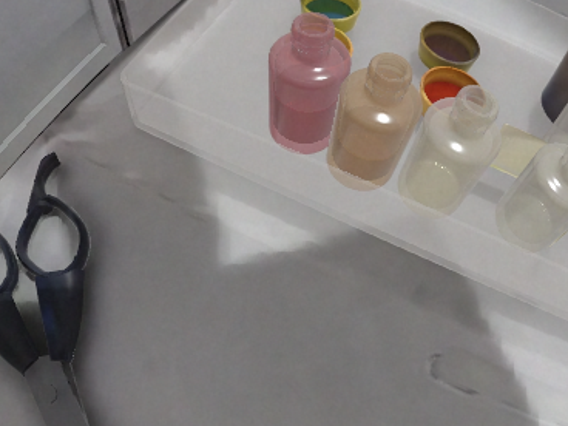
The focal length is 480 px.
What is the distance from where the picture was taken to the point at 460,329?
0.462ft

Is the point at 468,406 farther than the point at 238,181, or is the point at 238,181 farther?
the point at 238,181

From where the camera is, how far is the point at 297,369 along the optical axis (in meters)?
0.134

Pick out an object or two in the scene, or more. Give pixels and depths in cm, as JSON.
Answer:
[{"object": "black handled scissors", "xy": [3, 315], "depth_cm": 12.8}, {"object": "small clear bottle", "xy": [537, 215], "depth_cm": 13.1}]

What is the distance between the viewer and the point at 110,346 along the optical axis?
5.26 inches

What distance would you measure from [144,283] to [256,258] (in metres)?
0.036

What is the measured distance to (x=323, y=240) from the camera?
0.153 m

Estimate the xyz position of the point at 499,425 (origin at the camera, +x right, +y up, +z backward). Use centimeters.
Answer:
(6.6, -6.7, -12.7)

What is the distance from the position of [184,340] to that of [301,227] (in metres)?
0.052

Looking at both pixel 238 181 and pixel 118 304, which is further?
pixel 238 181

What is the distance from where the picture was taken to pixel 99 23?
80.4cm

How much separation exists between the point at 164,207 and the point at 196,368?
5.4cm

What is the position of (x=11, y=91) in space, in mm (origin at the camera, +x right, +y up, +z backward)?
(-462, 196, -693)

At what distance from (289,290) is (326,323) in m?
0.015

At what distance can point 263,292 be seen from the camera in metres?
0.144

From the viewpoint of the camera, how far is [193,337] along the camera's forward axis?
137 mm

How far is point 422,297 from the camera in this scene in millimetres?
146
